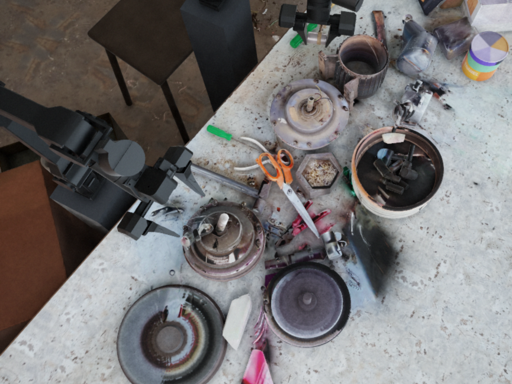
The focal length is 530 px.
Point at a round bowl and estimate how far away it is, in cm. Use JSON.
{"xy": [397, 167], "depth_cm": 126.0}
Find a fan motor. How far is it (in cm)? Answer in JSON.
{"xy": [311, 305], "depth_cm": 112.6}
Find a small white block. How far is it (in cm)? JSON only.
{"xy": [237, 315], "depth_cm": 117.3}
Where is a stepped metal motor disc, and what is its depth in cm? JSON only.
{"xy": [309, 118], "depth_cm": 128.6}
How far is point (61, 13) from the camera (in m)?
2.472
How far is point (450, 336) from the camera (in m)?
1.198
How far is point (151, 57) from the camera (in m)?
1.817
